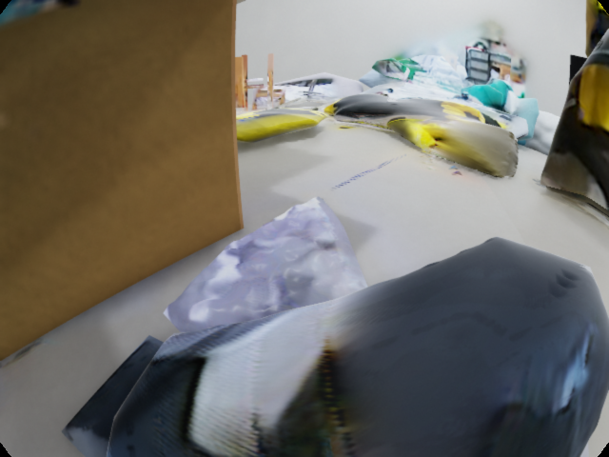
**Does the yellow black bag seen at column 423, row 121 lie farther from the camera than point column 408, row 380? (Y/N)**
Y

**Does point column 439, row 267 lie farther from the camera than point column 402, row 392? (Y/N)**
Y

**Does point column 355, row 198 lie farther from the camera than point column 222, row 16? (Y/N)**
Y

